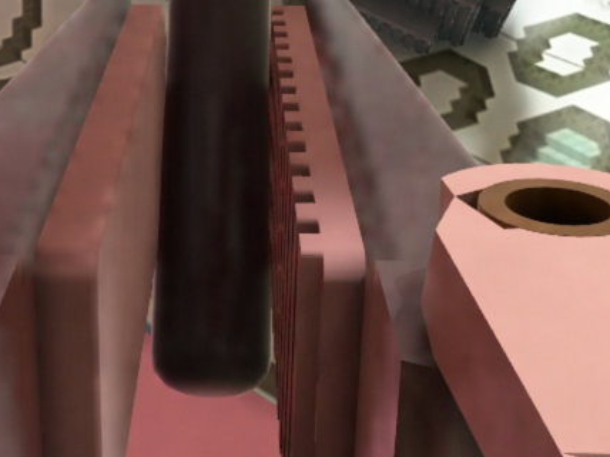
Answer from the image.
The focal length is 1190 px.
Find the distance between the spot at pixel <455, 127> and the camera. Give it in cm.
Somewhere near 28.2 centimeters.
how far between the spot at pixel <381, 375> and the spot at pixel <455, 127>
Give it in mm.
Roughly 236 millimeters.
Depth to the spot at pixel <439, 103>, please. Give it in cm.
I'd estimate 28.5 centimeters.
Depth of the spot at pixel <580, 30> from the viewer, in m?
Depth: 0.297 meters.
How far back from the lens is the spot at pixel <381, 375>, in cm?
5.0 centimeters or so.
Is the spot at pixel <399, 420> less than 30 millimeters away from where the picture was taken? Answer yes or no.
no
